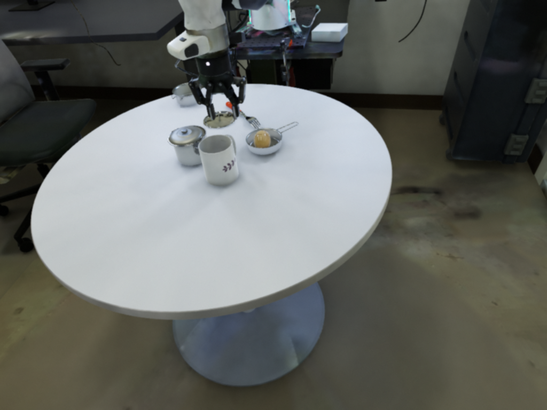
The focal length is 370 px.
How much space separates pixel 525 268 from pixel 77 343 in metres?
1.819

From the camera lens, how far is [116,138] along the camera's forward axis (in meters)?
1.121

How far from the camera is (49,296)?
1617mm

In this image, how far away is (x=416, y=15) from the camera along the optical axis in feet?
7.042

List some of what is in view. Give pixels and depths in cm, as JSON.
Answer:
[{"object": "white mug", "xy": [219, 169], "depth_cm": 87.4}, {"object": "steel lid", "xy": [186, 134], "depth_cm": 94.9}, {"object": "small steel pan", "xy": [276, 140], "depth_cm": 103.7}, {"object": "white box", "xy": [327, 33], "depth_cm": 130.2}]

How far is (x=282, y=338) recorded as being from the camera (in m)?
1.365

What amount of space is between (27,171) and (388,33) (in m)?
2.387

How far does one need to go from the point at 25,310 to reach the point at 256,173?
4.258ft

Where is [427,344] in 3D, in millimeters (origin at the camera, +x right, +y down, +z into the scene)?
(548, 498, 1328)

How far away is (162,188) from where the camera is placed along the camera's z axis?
0.924m

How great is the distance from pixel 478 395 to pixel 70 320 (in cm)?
152.5

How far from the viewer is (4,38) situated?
1.942 m

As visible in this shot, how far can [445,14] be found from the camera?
210.9cm

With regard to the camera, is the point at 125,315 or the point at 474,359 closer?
the point at 474,359

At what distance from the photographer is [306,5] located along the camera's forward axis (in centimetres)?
168.2

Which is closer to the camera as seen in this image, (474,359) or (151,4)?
(474,359)

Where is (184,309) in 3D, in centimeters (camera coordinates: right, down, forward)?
(-15.9, 18.7, 66.3)

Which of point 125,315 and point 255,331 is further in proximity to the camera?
point 125,315
